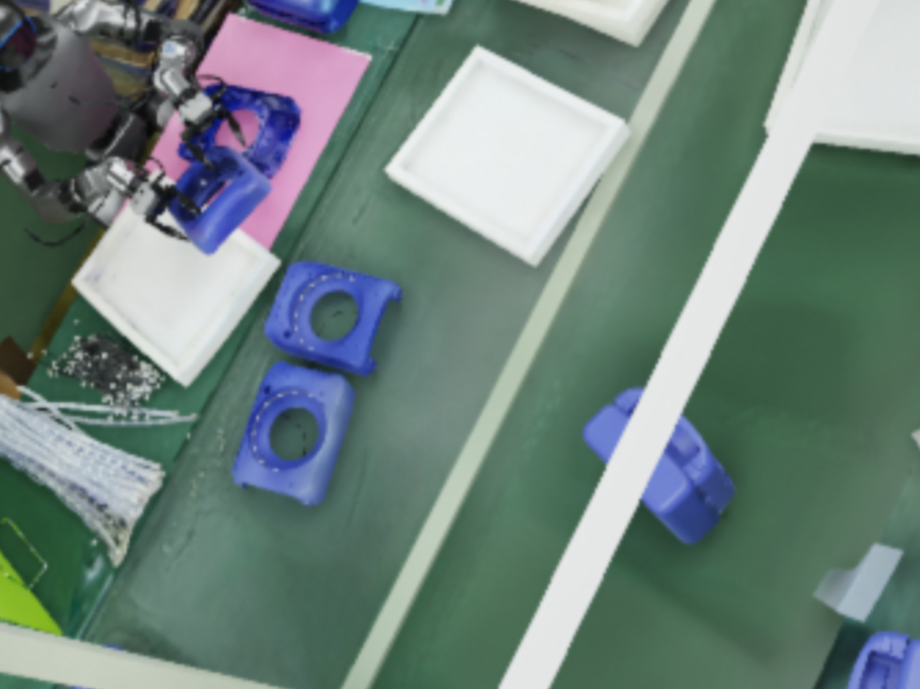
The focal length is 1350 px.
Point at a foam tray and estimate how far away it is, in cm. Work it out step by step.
Position in the image: (469, 155)
Opposite edges: (460, 223), (552, 85)
Apparent size = √((552 − 460)² + (223 − 85)²) = 166 px
True size ≈ 28.9 cm
Depth = focal length × true size / apparent size = 1350 × 28.9 / 166 = 235.0 cm
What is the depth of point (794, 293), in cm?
208.9
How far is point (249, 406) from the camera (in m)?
2.438
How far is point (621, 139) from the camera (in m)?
2.272
